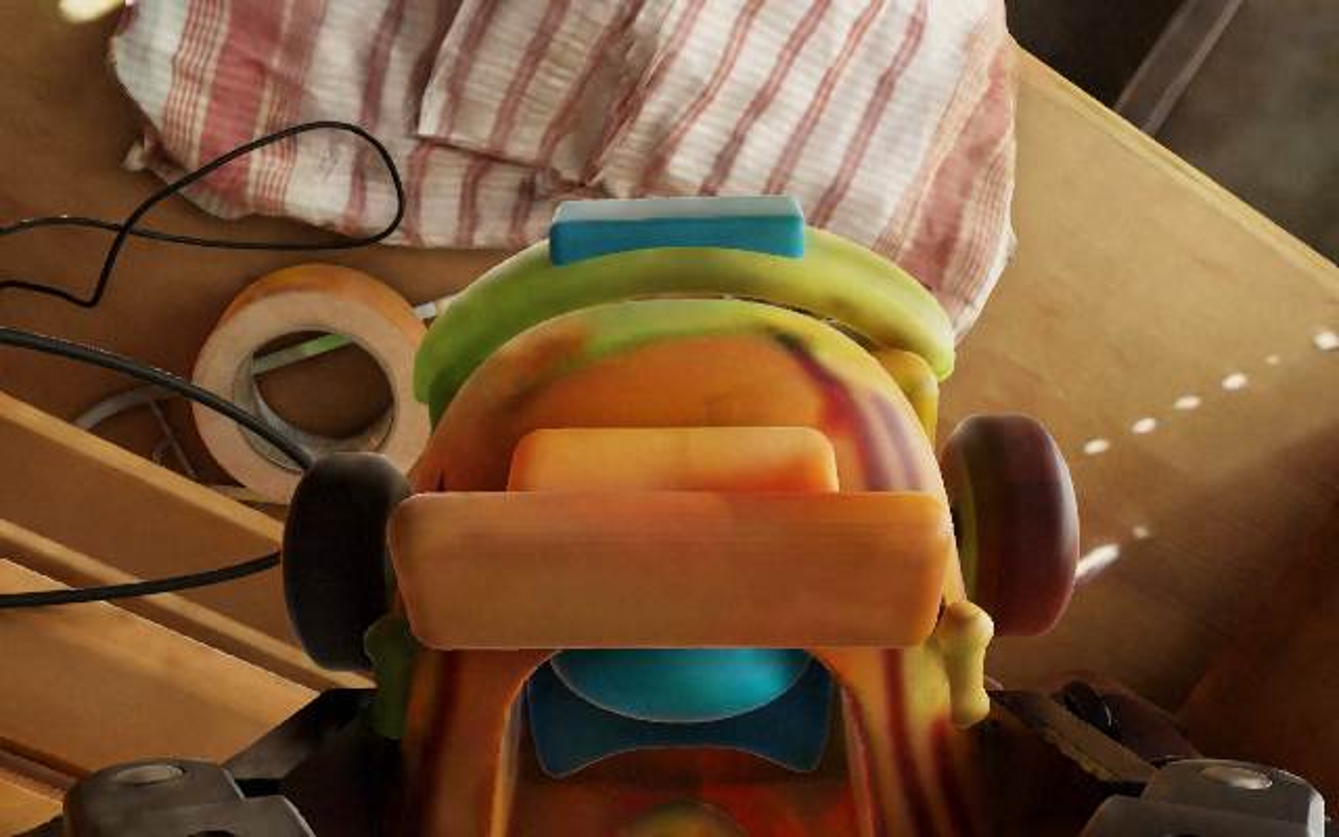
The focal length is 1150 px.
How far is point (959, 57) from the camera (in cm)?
56.6
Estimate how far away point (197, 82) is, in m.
0.542
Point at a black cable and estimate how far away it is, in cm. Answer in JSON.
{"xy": [183, 183], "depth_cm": 51.0}
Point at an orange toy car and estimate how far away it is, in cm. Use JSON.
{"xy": [718, 637], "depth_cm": 9.8}
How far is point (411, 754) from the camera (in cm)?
12.0
